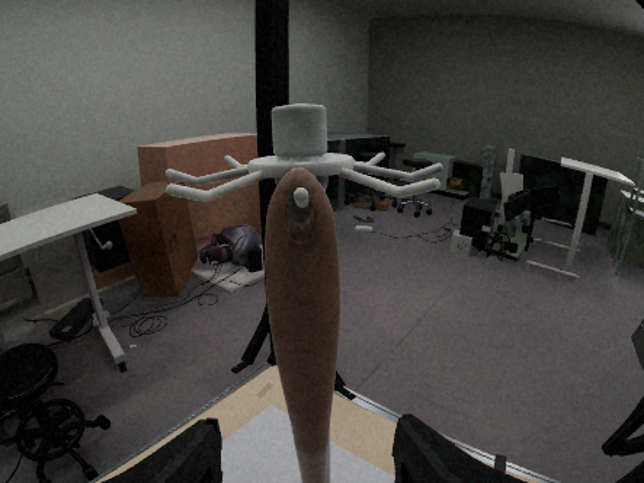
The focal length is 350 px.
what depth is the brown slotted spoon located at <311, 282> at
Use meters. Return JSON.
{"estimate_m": 0.10}
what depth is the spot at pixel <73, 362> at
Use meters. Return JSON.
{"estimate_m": 1.44}
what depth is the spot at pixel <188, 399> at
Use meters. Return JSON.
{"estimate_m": 1.32}
